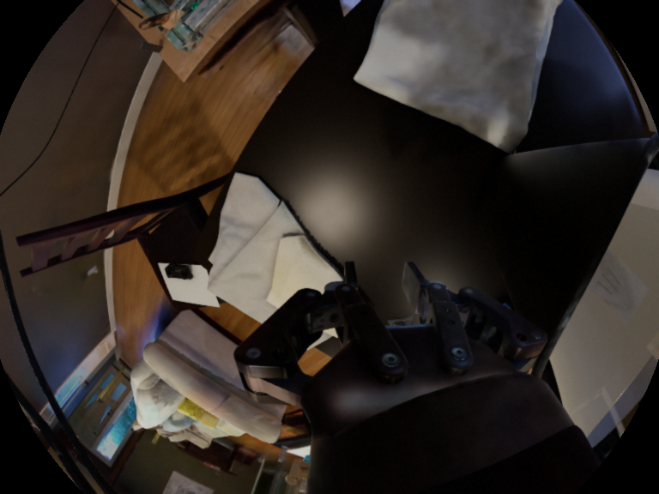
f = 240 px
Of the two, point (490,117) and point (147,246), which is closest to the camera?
point (490,117)
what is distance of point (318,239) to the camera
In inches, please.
15.3
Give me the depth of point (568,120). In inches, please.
8.6
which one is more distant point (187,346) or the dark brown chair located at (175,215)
point (187,346)
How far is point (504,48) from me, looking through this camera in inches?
7.5
